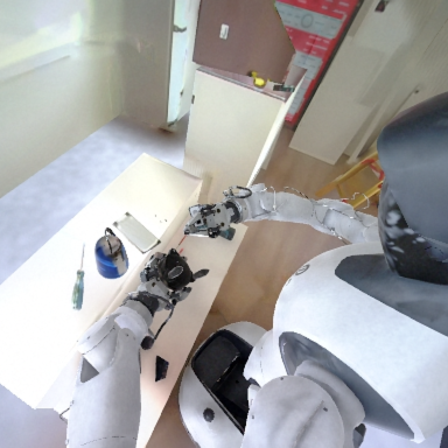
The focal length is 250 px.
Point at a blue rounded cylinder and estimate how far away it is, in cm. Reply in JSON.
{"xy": [107, 258], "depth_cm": 67.0}
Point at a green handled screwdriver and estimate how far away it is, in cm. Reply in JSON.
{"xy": [76, 307], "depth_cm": 66.6}
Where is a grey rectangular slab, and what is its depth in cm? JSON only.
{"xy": [131, 230], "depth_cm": 85.2}
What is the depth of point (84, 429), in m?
0.35
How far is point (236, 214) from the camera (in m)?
0.68
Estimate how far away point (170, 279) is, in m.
0.59
